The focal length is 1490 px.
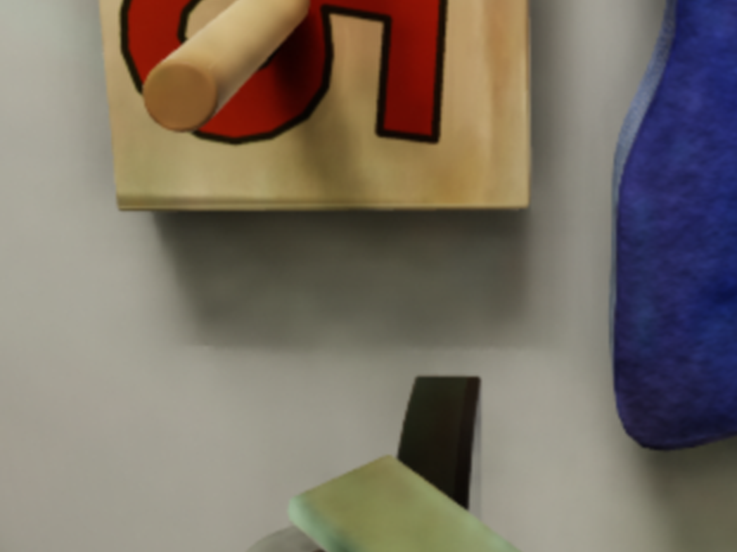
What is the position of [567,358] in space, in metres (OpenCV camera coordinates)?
(0.028, 0.012, 0.210)

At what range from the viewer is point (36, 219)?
8.34 inches

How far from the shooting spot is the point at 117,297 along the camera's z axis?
21.4 centimetres

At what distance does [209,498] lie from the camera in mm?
224

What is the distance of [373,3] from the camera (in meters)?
0.18

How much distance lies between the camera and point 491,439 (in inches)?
8.49

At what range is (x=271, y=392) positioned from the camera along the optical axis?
0.712 feet

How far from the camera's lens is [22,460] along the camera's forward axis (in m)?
0.23

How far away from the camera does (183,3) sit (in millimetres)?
185

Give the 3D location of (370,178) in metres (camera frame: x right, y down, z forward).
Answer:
(0.000, -0.012, 0.190)

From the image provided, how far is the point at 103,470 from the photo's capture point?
224 mm

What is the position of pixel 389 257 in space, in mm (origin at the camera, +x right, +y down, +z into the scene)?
(3, -3, 208)
